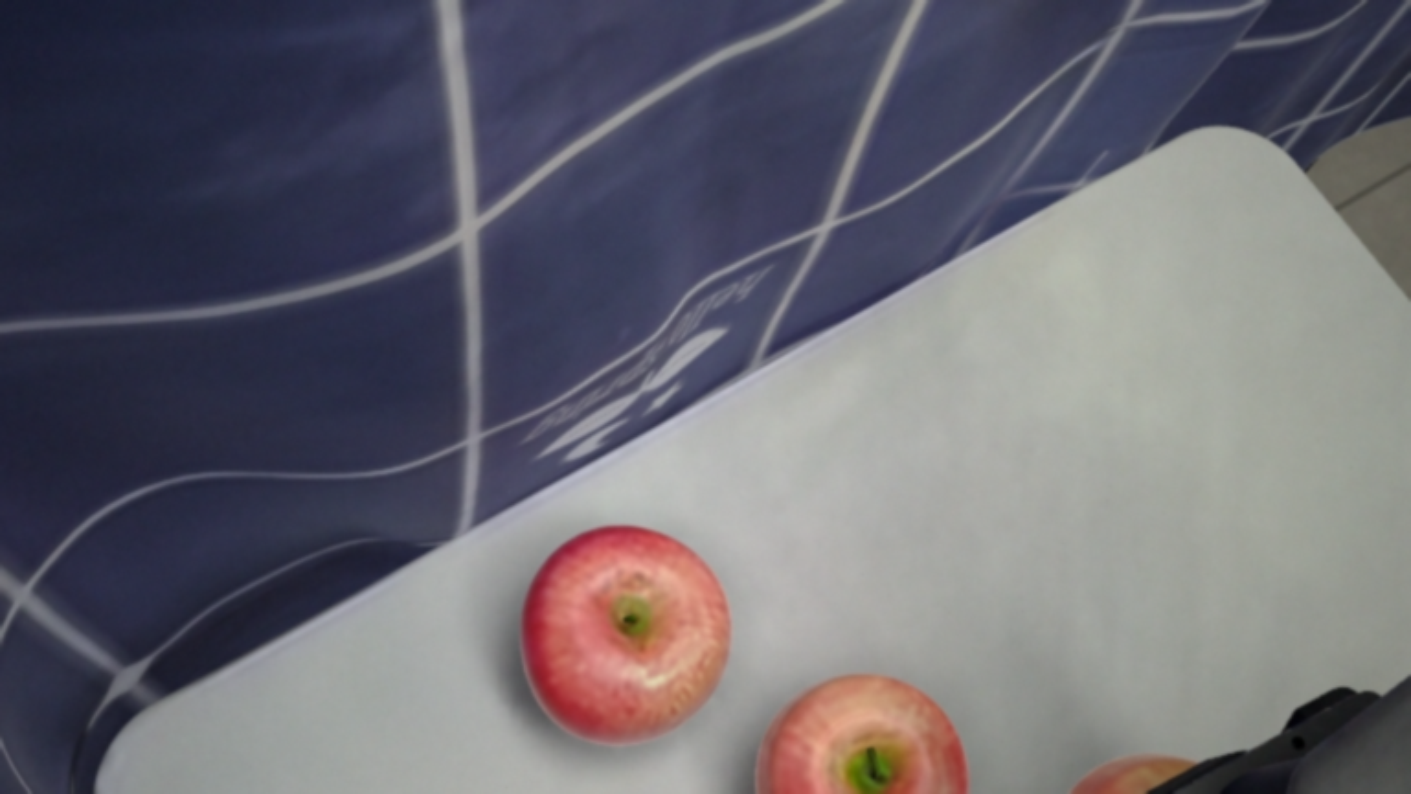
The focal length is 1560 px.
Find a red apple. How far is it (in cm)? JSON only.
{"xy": [599, 657], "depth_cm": 55.6}
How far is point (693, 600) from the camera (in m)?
0.568
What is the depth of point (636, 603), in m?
0.571
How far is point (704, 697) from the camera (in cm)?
57.6
